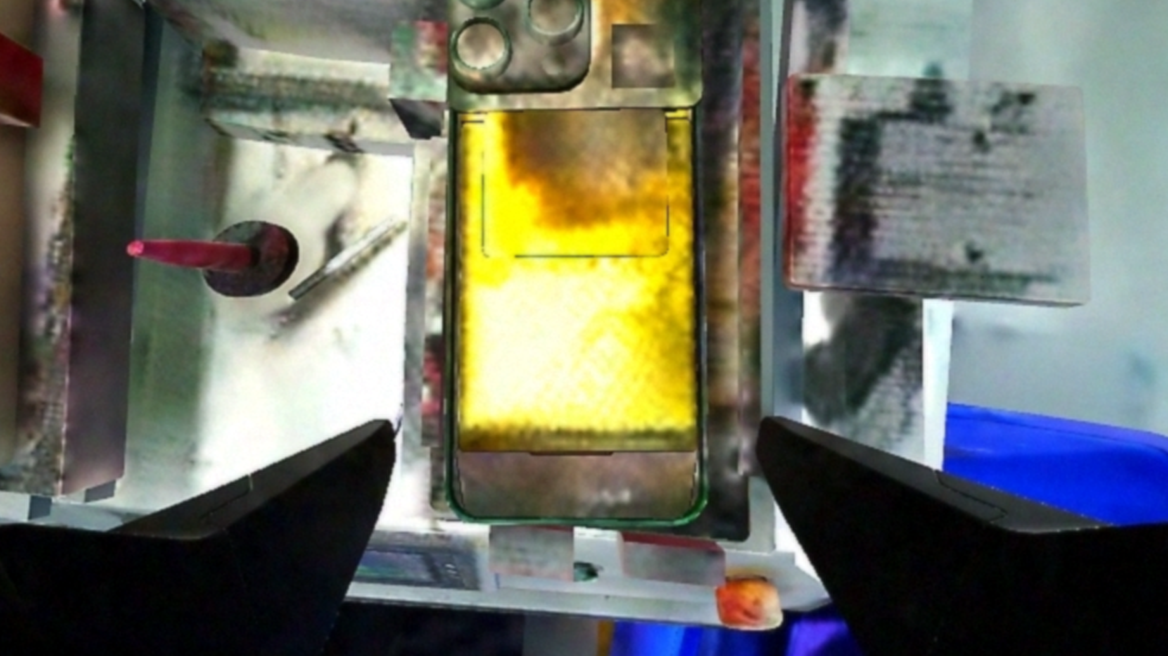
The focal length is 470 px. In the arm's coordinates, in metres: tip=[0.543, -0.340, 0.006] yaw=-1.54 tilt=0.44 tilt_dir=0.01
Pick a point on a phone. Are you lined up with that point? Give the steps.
Phone: at (603, 164)
Where the gripper would land: (572, 436)
Gap right in the picture ≈ 0.009 m
Gap up in the picture ≈ 0.072 m
Picture right, in the arm's axes = (cos(yaw), sin(yaw)) = (cos(-1.54), sin(-1.54)) = (0.031, -1.000)
Picture up, in the arm's axes = (-sin(yaw), cos(yaw)) = (1.000, 0.031)
Move = gap right × picture right + gap up × picture up = 0.009 × (0.031, -1.000) + 0.072 × (1.000, 0.031) = (0.072, -0.007) m
New position = tip + move = (0.543, -0.340) + (0.072, -0.007) = (0.615, -0.347) m
Length of the move = √(0.072² + (-0.007)²) = 0.072 m
Lined up (within 0.02 m)? 0.072 ≥ 0.02, so no
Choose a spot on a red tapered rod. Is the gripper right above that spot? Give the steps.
Red tapered rod: at (249, 266)
Where the gripper would land: (572, 436)
Gap right in the picture ≈ -0.129 m
Gap up in the picture ≈ 0.068 m
Picture right, in the arm's axes = (cos(yaw), sin(yaw)) = (cos(-1.54), sin(-1.54)) = (0.031, -1.000)
Picture up, in the arm's axes = (-sin(yaw), cos(yaw)) = (1.000, 0.031)
Move = gap right × picture right + gap up × picture up = -0.129 × (0.031, -1.000) + 0.068 × (1.000, 0.031) = (0.064, 0.131) m
New position = tip + move = (0.543, -0.340) + (0.064, 0.131) = (0.607, -0.209) m
Length of the move = √(0.064² + 0.131²) = 0.146 m
Lined up (within 0.02 m)? 0.146 ≥ 0.02, so no
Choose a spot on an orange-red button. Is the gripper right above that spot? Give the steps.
Orange-red button: at (747, 610)
Where the gripper would land: (572, 436)
Gap right in the picture ≈ 0.093 m
Gap up in the picture ≈ -0.093 m
Picture right, in the arm's axes = (cos(yaw), sin(yaw)) = (cos(-1.54), sin(-1.54)) = (0.031, -1.000)
Picture up, in the arm's axes = (-sin(yaw), cos(yaw)) = (1.000, 0.031)
Move = gap right × picture right + gap up × picture up = 0.093 × (0.031, -1.000) + (-0.093) × (1.000, 0.031) = (-0.090, -0.096) m
New position = tip + move = (0.543, -0.340) + (-0.090, -0.096) = (0.453, -0.436) m
Length of the move = √((-0.090)² + (-0.096)²) = 0.132 m
Lined up (within 0.02 m)? 0.132 ≥ 0.02, so no
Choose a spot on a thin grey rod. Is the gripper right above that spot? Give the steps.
Thin grey rod: at (336, 259)
Where the gripper would land: (572, 436)
Gap right in the picture ≈ -0.097 m
Gap up in the picture ≈ 0.073 m
Picture right, in the arm's axes = (cos(yaw), sin(yaw)) = (cos(-1.54), sin(-1.54)) = (0.031, -1.000)
Picture up, in the arm's axes = (-sin(yaw), cos(yaw)) = (1.000, 0.031)
Move = gap right × picture right + gap up × picture up = -0.097 × (0.031, -1.000) + 0.073 × (1.000, 0.031) = (0.070, 0.099) m
New position = tip + move = (0.543, -0.340) + (0.070, 0.099) = (0.613, -0.241) m
Length of the move = √(0.070² + 0.099²) = 0.121 m
Lined up (within 0.02 m)? 0.121 ≥ 0.02, so no
